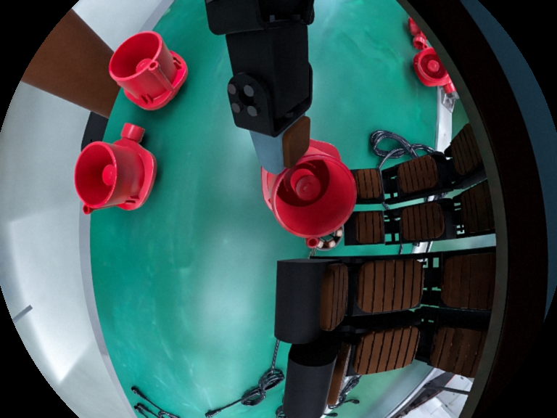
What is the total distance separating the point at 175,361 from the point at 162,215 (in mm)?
204

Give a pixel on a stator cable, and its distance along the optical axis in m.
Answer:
(399, 138), 0.181 m

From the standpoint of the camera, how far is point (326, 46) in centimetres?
16.7

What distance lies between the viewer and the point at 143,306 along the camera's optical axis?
171 millimetres

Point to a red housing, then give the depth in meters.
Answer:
(324, 178), 0.132 meters

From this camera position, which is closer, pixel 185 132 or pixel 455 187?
pixel 455 187

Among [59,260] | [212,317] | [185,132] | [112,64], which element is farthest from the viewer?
[59,260]

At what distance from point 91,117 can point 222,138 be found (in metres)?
0.815

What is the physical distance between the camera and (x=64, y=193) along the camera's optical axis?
70.4 cm

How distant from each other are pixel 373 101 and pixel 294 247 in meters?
0.182

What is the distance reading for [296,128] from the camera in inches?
2.79

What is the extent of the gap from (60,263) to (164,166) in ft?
5.160

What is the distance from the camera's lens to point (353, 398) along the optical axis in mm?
290

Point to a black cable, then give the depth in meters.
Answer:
[279,375], 0.204 meters

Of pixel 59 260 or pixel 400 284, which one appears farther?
pixel 59 260

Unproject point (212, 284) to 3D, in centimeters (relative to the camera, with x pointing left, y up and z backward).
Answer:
(6.5, -7.5, -18.1)

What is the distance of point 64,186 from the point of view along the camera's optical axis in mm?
699

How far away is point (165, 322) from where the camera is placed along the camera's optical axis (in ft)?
0.583

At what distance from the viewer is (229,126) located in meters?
0.164

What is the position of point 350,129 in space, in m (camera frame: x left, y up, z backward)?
(-0.074, 0.082, -0.184)
